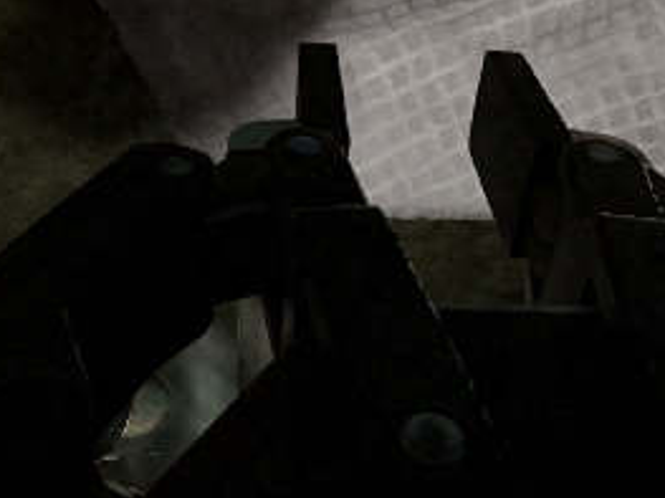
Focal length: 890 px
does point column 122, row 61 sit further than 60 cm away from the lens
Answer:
no
